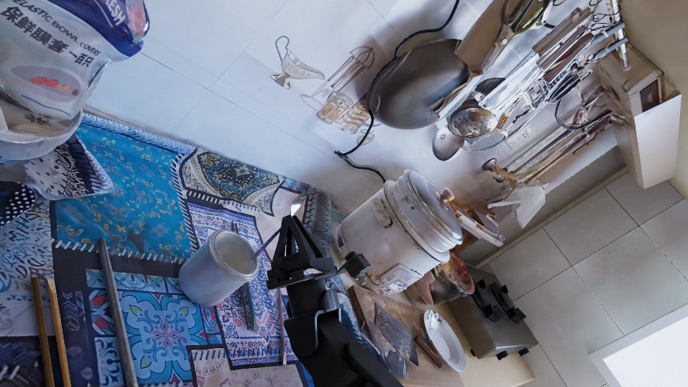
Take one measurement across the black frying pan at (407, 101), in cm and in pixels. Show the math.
Actual size ≈ 21.0 cm
Edges: (371, 112), (465, 65)
Apparent size = √((465 - 371)² + (112 - 65)²) = 105 px
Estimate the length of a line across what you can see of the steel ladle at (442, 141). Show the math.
Actual size ≈ 7.8 cm
Edges: (434, 135), (458, 154)
Apparent size = √((458 - 434)² + (154 - 135)²) = 31 px
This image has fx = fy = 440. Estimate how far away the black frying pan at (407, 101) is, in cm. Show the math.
Distance from the camera = focal length · actual size / apparent size = 440 · 21.0 / 105 = 88.0 cm
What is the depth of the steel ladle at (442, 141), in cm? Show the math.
Distance from the camera = focal length · actual size / apparent size = 440 · 7.8 / 31 = 110.7 cm
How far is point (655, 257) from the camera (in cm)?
175.8
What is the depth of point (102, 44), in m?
0.54
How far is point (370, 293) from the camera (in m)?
1.14
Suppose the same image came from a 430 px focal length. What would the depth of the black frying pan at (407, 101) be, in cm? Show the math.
Distance from the camera = focal length · actual size / apparent size = 430 · 21.0 / 105 = 86.0 cm
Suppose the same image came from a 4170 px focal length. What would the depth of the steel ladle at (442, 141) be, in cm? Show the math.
Distance from the camera = focal length · actual size / apparent size = 4170 · 7.8 / 31 = 1049.2 cm
